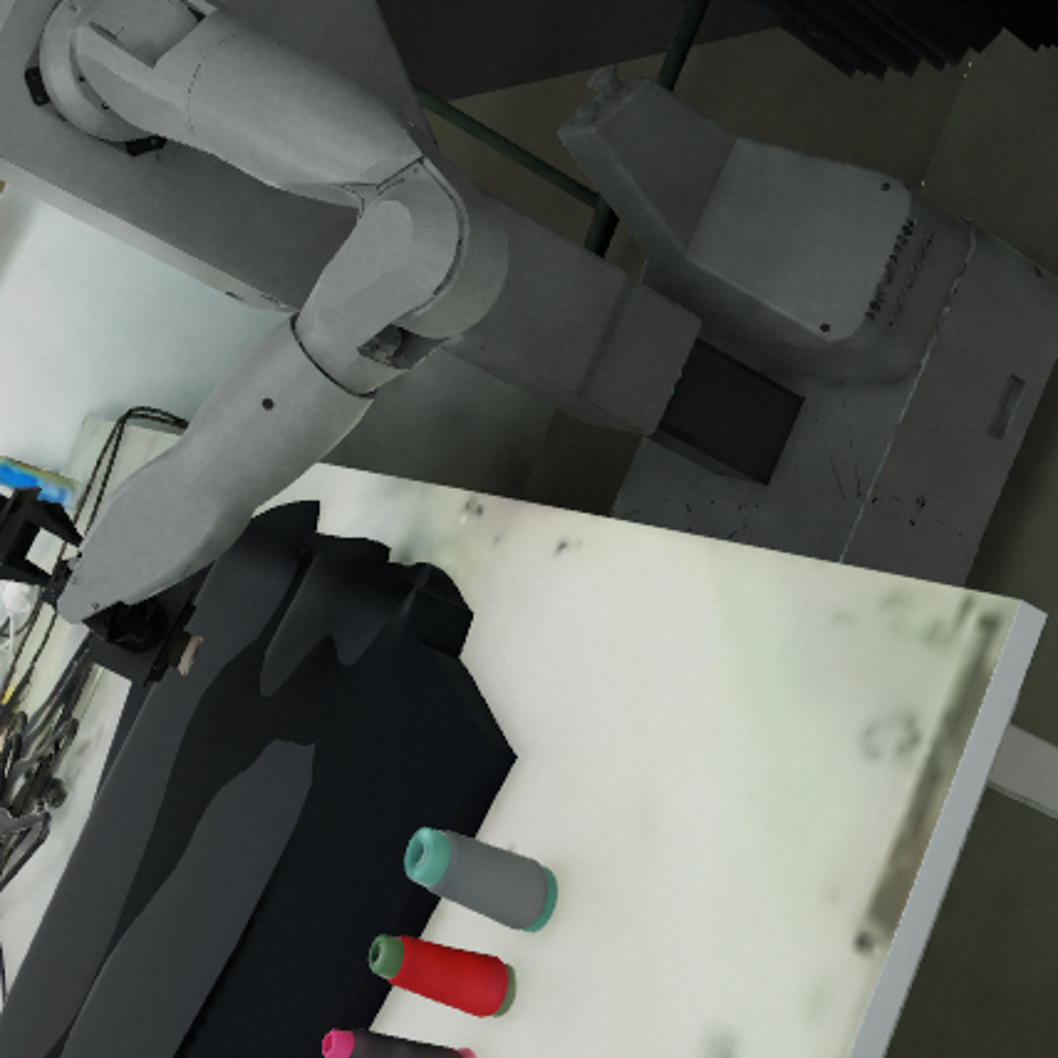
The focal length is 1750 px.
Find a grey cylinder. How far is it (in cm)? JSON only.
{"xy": [511, 883], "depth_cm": 126.3}
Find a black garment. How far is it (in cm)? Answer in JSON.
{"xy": [263, 813], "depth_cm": 160.7}
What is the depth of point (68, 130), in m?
1.74
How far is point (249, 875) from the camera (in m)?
1.58
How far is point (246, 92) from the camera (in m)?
1.47
